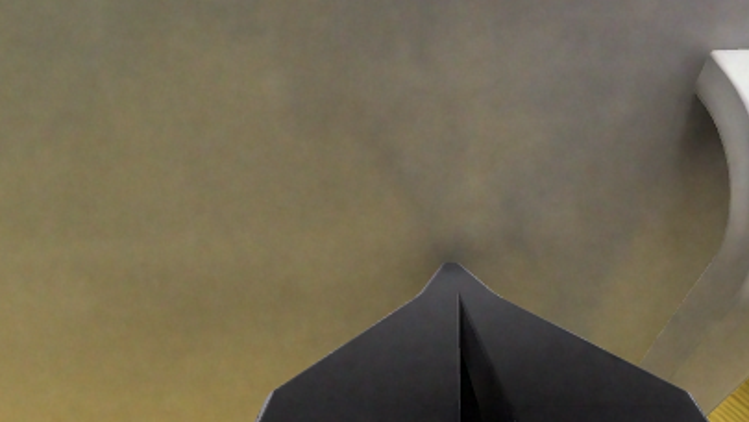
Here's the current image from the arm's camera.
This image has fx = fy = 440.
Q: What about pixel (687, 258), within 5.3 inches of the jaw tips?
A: Yes.
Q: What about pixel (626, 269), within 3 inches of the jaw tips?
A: Yes.
